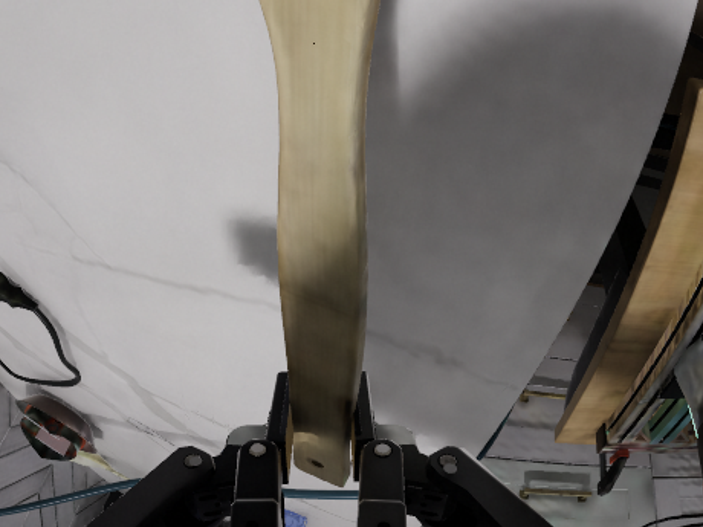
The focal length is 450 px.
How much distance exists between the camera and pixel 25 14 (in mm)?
134

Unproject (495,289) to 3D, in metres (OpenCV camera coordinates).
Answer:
(0.064, 0.012, 0.193)

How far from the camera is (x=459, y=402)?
0.867 feet

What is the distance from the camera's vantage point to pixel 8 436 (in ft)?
1.748

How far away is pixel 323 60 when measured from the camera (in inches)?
2.60

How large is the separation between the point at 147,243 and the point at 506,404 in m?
0.228

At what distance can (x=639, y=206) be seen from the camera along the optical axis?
1.105m

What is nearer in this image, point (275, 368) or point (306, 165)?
point (306, 165)

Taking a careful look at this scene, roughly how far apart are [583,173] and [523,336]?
0.095m

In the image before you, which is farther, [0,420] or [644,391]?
[0,420]

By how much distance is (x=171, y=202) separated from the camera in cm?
19.5

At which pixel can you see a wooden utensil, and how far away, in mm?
(318,74), 68 mm

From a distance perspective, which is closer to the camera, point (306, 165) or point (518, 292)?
point (306, 165)

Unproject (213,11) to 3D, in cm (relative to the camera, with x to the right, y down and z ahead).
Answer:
(-4.6, -8.5, 13.0)

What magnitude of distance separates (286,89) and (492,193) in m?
0.109

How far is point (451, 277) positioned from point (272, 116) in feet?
0.331

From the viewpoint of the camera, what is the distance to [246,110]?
0.156m

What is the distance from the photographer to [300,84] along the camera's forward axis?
0.071 m
